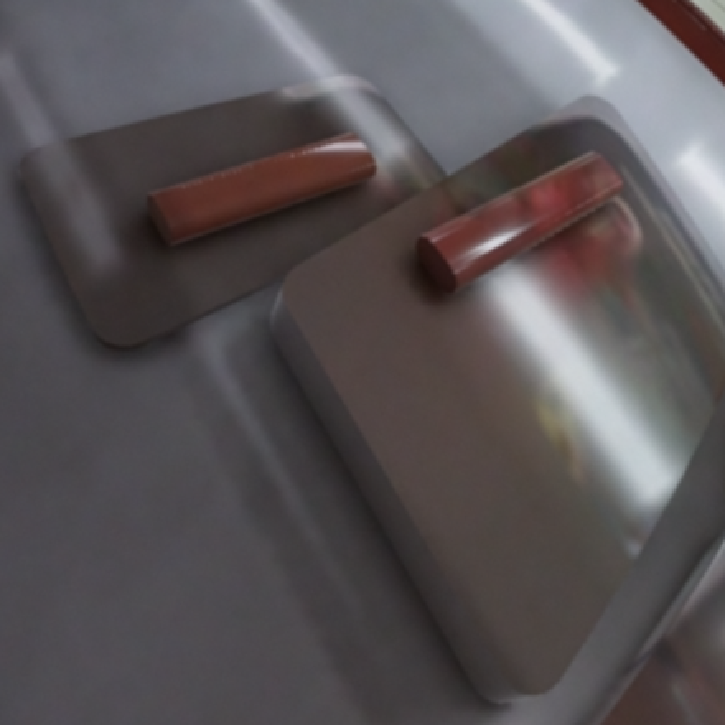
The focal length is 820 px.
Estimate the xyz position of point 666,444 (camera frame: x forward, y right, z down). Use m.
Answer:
(0.285, 0.111, 0.031)

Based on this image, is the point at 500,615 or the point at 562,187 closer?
the point at 500,615

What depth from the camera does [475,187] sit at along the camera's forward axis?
31.7 centimetres

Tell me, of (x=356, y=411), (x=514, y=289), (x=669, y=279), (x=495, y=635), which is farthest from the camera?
(x=669, y=279)

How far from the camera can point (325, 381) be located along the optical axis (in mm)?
263

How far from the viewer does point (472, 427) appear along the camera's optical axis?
266mm

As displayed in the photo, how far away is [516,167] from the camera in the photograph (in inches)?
12.98

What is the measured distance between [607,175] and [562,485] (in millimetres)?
136

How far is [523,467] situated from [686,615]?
0.084 metres

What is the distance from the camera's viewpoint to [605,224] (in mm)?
329

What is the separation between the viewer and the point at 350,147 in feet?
1.039

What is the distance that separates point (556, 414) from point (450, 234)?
0.238ft

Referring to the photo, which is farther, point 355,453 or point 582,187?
point 582,187

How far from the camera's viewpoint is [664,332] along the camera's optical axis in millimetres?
310

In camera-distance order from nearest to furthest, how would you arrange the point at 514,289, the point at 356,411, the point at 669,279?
1. the point at 356,411
2. the point at 514,289
3. the point at 669,279

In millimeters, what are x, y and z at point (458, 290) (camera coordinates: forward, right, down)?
(290, 35, -25)

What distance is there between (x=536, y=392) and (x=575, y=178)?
0.315 feet

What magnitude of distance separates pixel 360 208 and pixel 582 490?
13.8 cm

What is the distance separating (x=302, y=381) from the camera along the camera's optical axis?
10.94 inches

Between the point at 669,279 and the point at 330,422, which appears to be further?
the point at 669,279

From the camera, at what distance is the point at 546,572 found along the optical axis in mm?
249

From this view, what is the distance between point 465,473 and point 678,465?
0.282 feet

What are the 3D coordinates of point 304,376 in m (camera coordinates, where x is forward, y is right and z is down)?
(0.275, -0.020, 0.005)
